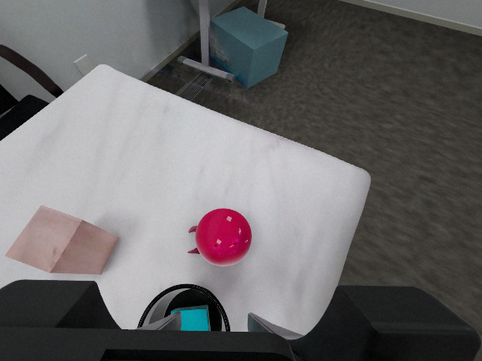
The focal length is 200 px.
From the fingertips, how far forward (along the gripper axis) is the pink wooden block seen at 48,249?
Around 8.3 centimeters forward.
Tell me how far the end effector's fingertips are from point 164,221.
I estimate 21.9 centimeters.
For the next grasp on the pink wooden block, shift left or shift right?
Left!
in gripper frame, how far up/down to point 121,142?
The gripper should go 8.9 centimeters up.
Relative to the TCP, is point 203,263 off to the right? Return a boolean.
False
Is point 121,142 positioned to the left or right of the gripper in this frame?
Left!
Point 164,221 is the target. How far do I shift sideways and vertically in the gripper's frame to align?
Shift 8.7 centimeters left and 3.3 centimeters down.
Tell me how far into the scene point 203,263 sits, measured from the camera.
Roughly 30.6 centimeters.
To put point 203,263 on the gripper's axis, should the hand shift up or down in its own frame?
It's down in the gripper's frame.
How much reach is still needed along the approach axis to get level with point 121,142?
Approx. 31.2 centimeters.
